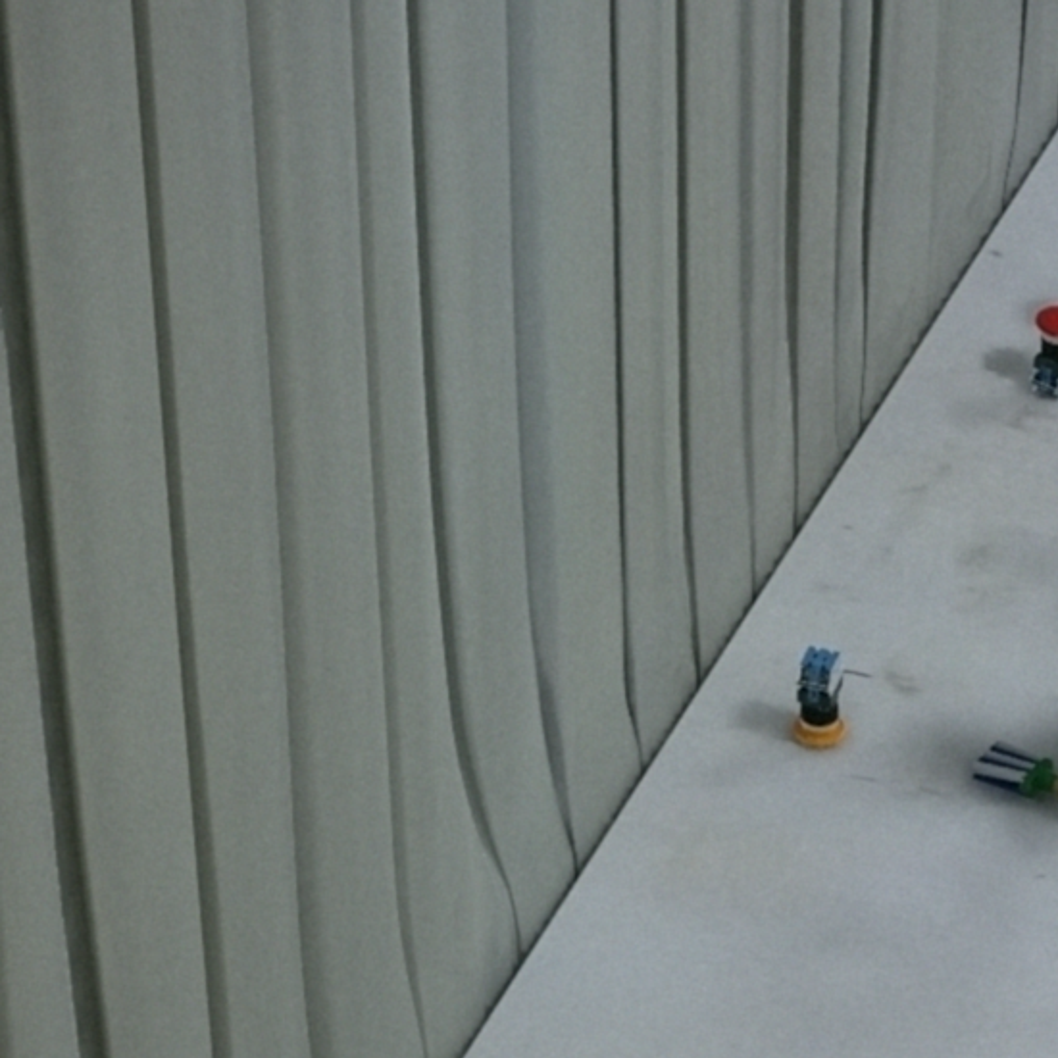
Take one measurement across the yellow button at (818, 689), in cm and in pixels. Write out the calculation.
Real size ≈ 7.9 cm
Edge pixels: (818, 650), (818, 745)
Size in the image = 745 - 650 = 95 px
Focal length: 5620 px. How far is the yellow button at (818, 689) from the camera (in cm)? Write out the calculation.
Depth = focal length · real size / size in the image = 5620 · 7.9 / 95 = 467.3 cm
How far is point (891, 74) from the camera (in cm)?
467.3
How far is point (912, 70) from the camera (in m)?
4.720
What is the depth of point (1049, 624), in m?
4.587
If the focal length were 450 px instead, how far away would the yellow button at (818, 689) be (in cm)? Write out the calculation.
Depth = focal length · real size / size in the image = 450 · 7.9 / 95 = 37.4 cm
